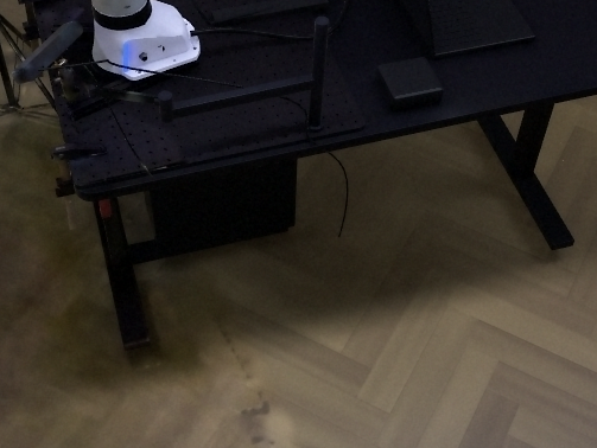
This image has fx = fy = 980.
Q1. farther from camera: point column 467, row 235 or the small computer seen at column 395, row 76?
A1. point column 467, row 235

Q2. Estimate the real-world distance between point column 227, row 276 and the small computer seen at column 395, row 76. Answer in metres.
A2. 0.87m

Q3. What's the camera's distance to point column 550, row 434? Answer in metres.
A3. 2.42m

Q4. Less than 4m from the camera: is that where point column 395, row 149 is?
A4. yes

